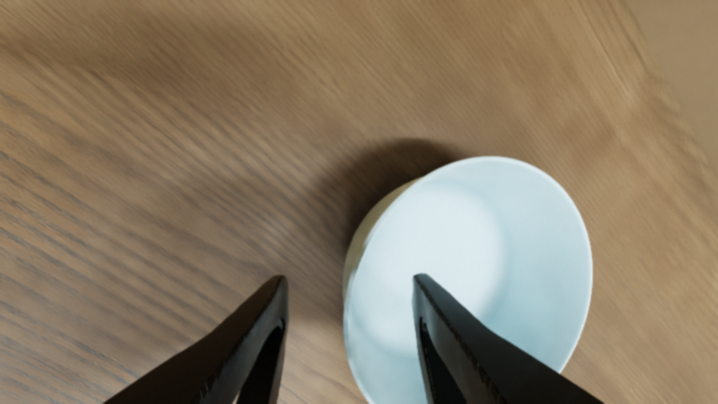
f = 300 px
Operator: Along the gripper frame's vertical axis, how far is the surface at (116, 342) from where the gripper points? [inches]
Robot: 1.6 in down
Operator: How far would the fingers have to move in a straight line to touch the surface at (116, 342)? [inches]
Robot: 4.3 in
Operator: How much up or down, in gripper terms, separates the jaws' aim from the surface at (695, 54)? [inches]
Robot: 2.6 in up
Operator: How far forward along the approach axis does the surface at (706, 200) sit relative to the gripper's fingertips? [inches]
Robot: 4.9 in
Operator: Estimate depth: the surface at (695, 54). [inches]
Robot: 7.3 in
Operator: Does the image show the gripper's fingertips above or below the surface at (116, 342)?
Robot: Above
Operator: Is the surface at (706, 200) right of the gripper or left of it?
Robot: Right
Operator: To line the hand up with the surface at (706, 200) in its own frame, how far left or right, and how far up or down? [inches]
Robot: 11.0 in right / 1.4 in down
